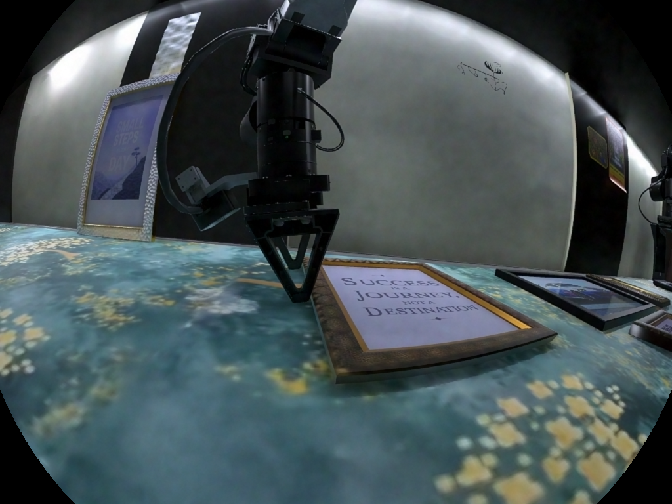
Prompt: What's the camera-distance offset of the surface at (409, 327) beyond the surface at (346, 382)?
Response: roughly 56 millimeters

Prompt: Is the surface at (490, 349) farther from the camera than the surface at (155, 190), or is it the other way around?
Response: the surface at (155, 190)

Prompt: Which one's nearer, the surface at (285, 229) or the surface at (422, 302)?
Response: the surface at (285, 229)

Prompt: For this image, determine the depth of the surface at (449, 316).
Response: roughly 188 millimeters

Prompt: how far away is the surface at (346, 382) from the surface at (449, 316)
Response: roughly 118 millimeters

